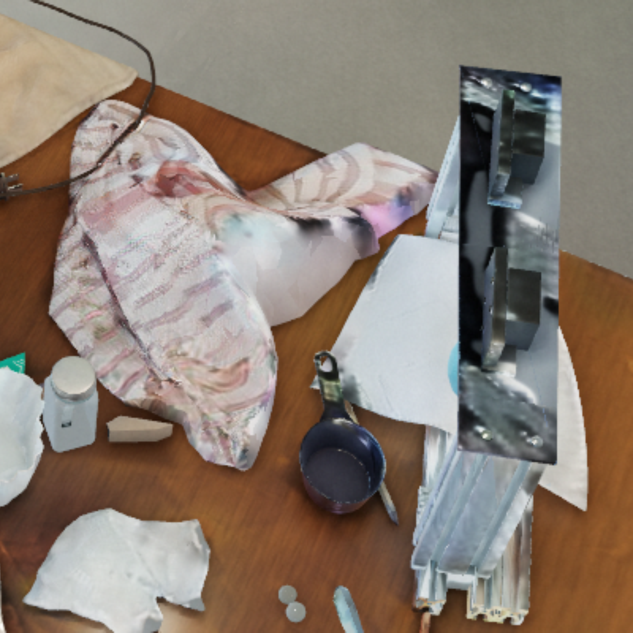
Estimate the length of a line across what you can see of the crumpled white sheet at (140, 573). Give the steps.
True size ≈ 15.1 cm
Edges: (44, 561), (204, 582)
Size in pixels = √((204 − 44)² + (582 − 561)²) = 161 px
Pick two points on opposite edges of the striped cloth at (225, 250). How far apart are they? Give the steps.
True size ≈ 32.0 cm
Edges: (71, 146), (309, 307)
Size in pixels = √((309 − 71)² + (307 − 146)²) = 287 px
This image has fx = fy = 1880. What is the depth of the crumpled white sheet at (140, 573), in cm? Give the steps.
Distance = focal length × true size ÷ size in pixels = 1880 × 15.1 ÷ 161 = 176.3 cm
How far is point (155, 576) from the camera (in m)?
1.766
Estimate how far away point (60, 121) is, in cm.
205.4
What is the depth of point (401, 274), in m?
1.960
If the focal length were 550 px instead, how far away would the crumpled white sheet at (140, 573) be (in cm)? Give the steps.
Distance = focal length × true size ÷ size in pixels = 550 × 15.1 ÷ 161 = 51.6 cm
